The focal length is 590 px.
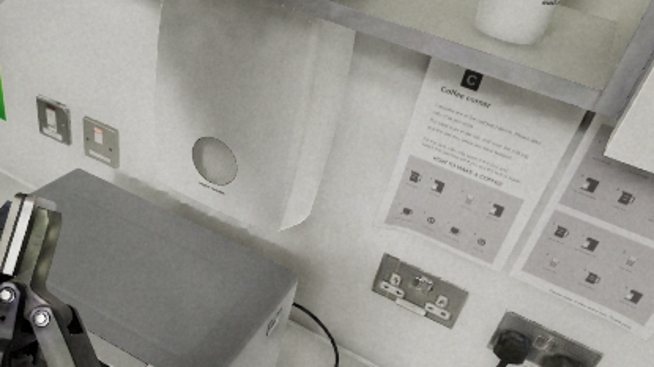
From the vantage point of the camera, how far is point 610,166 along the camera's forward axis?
2.498ft

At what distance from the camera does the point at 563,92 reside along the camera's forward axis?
1.621 feet

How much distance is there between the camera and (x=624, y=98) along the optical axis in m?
0.48

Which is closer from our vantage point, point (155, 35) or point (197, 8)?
point (197, 8)

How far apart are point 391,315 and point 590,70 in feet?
1.96

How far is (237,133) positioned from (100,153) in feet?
1.51

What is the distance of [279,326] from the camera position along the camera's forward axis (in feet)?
2.91

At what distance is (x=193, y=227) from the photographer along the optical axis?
905 mm

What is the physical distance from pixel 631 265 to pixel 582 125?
205mm

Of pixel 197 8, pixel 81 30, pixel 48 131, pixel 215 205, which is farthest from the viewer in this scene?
pixel 48 131

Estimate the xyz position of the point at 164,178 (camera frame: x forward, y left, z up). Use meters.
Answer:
(0.917, 0.258, 0.008)

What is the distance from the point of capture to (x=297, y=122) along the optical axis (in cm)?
77.5

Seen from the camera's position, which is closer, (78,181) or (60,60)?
(78,181)

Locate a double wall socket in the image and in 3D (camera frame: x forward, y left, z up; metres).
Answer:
[440, 298], at (0.948, -0.181, -0.185)

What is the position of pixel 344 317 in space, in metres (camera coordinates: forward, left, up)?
(1.058, -0.031, -0.244)

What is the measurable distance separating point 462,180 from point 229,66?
36.1 cm

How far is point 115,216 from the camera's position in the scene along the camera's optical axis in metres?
0.88

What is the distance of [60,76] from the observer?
110.6cm
